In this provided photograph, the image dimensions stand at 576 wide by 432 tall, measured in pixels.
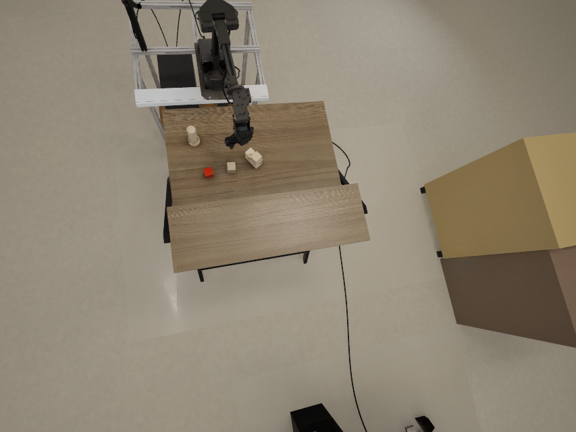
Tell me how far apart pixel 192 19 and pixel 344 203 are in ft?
3.236

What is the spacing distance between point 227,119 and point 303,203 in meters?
0.455

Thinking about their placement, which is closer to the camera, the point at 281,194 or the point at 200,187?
the point at 281,194

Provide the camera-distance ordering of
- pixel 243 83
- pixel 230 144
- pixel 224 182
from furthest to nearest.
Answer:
pixel 243 83 > pixel 224 182 > pixel 230 144

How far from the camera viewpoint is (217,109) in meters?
1.137

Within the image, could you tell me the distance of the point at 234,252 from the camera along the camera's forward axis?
2.997 feet

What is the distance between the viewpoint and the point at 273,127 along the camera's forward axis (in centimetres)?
116.8

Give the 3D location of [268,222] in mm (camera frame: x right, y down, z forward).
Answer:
(-62, 20, 953)

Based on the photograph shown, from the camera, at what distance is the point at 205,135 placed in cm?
110.8

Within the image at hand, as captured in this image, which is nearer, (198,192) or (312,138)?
(198,192)

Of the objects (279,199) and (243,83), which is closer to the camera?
(279,199)

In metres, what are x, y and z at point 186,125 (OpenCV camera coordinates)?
(-0.376, -0.333, 1.100)

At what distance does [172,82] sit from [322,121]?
73.7 cm

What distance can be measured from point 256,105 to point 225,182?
1.108ft

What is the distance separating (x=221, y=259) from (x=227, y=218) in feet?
0.420

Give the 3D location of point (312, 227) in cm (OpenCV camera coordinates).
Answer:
(7.9, 3.8, 97.8)

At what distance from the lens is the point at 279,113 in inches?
46.66

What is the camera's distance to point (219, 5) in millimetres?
795

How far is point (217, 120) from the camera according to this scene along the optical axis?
1128mm

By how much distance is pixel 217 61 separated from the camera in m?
1.030

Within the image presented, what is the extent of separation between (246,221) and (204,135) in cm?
39.9

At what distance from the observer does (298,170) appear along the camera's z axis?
1153mm

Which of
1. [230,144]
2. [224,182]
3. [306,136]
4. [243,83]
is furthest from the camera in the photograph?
[243,83]
